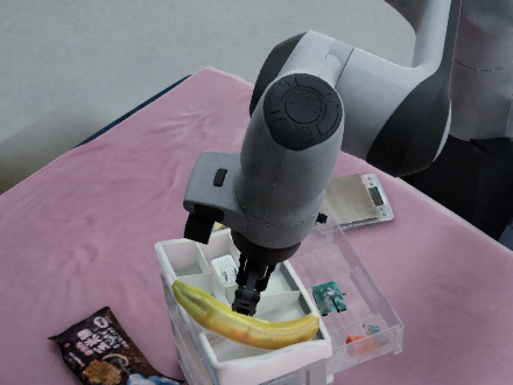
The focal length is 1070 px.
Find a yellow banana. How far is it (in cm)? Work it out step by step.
Location: (232, 323)
Endpoints: (181, 306), (312, 337)
Size in the image = √((312 − 181)² + (337 − 306)²) = 135 px
Real size ≈ 16.0 cm
Depth = focal length × real size ÷ size in the image = 1070 × 16.0 ÷ 135 = 126.8 cm
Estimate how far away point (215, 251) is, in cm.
138.6
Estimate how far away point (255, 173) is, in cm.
95.7
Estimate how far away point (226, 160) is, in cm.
105.4
